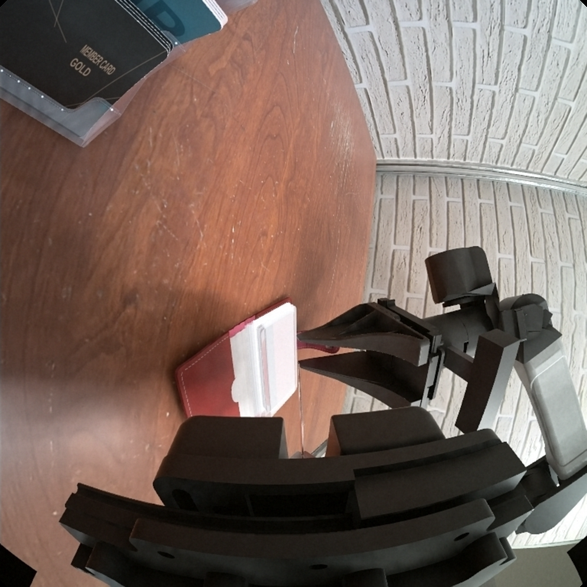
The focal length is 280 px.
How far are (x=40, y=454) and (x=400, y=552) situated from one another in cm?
14.4

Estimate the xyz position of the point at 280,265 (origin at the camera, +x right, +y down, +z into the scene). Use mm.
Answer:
(-13, -26, 266)

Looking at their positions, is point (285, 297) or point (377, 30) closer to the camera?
point (285, 297)

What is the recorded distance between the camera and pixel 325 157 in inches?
13.56

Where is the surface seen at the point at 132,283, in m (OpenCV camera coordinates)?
(-0.081, -0.005, 0.127)

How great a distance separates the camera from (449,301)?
0.907 ft

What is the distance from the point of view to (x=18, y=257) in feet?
0.235

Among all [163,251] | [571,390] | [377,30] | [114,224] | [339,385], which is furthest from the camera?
[339,385]

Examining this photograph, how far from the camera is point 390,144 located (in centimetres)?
64.2

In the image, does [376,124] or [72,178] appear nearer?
[72,178]

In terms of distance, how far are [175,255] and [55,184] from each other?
0.262 ft

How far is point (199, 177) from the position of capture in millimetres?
158

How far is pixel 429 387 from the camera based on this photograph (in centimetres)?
21.8

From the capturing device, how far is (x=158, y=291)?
0.143 meters

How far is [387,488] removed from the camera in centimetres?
3.2

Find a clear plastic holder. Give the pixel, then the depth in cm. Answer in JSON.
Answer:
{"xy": [84, 122], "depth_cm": 7.4}

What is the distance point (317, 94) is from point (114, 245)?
319 millimetres

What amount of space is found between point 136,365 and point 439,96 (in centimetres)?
67.1
